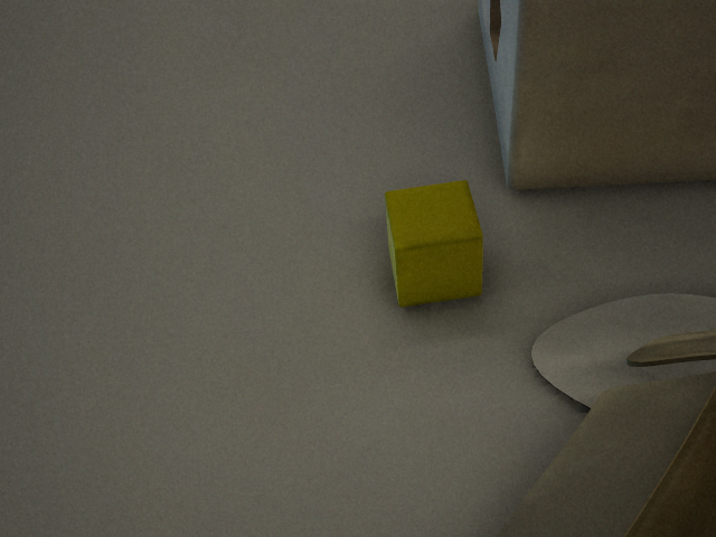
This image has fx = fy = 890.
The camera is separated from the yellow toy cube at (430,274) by 30cm.
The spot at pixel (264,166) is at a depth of 38cm.
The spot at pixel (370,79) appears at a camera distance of 41cm.
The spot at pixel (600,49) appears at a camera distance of 31cm.
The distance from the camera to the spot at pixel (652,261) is 32cm.
